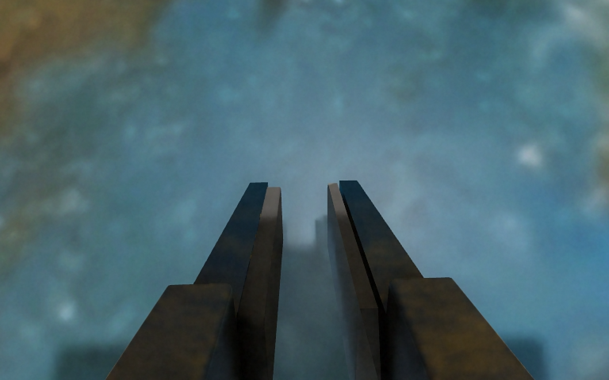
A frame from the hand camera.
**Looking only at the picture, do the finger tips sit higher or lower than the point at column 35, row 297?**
higher

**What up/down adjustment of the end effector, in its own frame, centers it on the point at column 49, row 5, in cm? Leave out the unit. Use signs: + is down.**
-6

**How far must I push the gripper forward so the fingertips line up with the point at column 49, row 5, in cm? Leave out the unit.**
9

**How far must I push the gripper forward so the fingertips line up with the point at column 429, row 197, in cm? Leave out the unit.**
4

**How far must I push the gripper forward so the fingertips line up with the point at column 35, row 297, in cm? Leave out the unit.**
3

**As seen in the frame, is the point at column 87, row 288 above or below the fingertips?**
below

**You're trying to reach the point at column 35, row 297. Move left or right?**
left

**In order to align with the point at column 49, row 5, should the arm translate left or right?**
left

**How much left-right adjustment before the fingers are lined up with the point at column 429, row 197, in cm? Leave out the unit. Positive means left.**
-5

